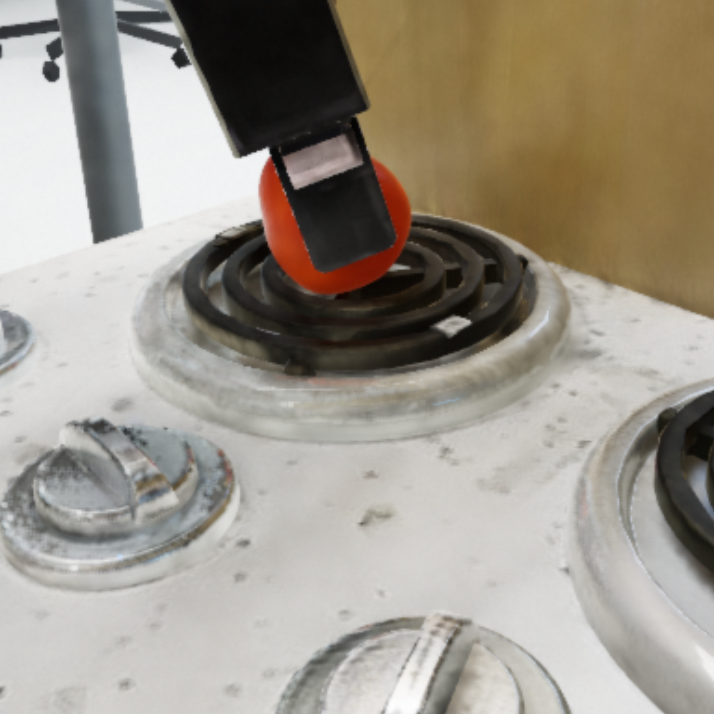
distance from camera to pixel x=662, y=655?
7.1 inches.
distance from camera to pixel x=462, y=270?
12.3 inches.
distance from camera to pixel x=601, y=77?
12.2 inches.
distance from camera to pixel x=670, y=162?
11.9 inches.
distance from camera to pixel x=296, y=60?
8.1 inches.
distance from camera to pixel x=335, y=88?
8.2 inches.
More than 4.4 inches between the camera and pixel x=58, y=568? Yes or no?
Yes.
